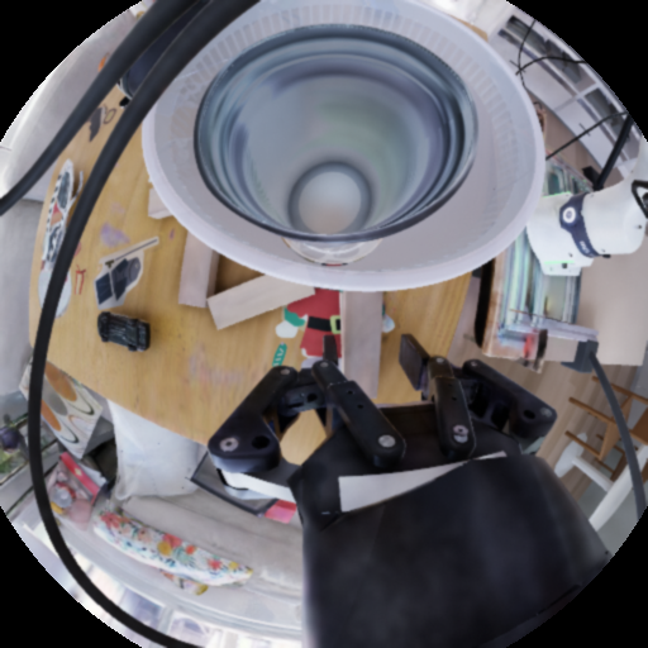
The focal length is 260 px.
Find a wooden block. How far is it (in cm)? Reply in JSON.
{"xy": [263, 295], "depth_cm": 17.2}
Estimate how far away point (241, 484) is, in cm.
7.1
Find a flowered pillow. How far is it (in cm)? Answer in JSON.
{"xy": [222, 572], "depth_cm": 62.0}
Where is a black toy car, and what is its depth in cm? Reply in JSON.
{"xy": [128, 334], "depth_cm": 16.8}
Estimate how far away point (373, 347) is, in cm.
16.4
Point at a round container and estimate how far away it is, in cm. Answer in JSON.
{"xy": [398, 118], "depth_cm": 9.6}
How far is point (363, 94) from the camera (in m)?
0.090
